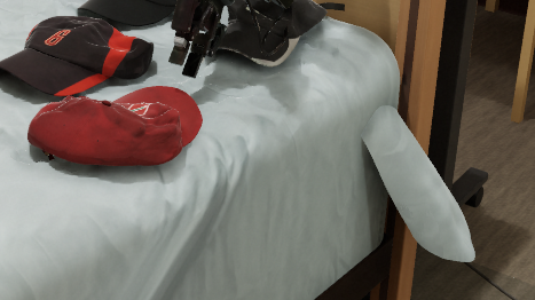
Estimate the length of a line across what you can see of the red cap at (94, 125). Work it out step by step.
Actual size ≈ 24.8 cm
Edge pixels: (28, 125), (201, 125)
Apparent size = 201 - 28 = 173 px
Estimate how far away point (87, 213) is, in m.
1.29
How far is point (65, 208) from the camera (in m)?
1.27
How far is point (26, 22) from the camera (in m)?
1.83
